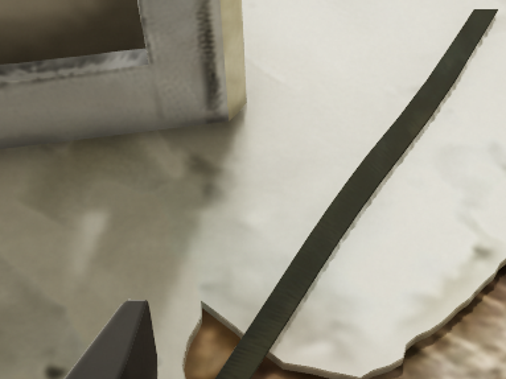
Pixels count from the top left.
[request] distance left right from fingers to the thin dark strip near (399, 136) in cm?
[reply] From here, 2.3 centimetres right.
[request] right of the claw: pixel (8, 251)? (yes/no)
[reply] No
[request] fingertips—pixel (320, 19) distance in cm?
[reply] 16.9 centimetres away.
